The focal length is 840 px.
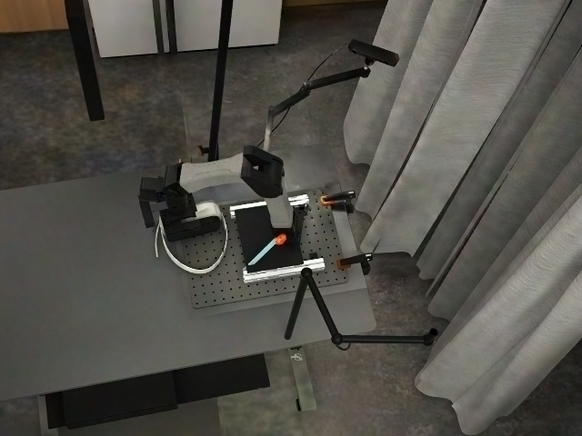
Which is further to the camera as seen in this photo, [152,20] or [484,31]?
[152,20]

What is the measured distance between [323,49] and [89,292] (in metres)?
2.09

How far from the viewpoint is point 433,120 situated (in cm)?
264.7

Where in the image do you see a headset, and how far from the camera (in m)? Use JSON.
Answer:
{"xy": [208, 222], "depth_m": 2.390}

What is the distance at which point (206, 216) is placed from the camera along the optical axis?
2.40 m

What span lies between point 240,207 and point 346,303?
417mm

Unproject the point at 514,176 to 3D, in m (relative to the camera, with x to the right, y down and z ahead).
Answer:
(0.661, -0.123, 2.492)

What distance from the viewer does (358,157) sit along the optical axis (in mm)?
3655

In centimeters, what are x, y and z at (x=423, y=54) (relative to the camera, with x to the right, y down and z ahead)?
(42.1, -52.2, 267.5)

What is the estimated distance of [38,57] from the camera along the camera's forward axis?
3.87m

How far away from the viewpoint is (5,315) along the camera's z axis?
230.5 centimetres

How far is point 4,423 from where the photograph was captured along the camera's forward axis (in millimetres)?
3145

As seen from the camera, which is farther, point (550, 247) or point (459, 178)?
point (459, 178)

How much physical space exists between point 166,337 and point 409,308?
4.703 ft

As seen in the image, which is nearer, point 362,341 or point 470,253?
point 362,341

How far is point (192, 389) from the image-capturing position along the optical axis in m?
3.16

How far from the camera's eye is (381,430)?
128.17 inches

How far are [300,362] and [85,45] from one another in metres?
2.05
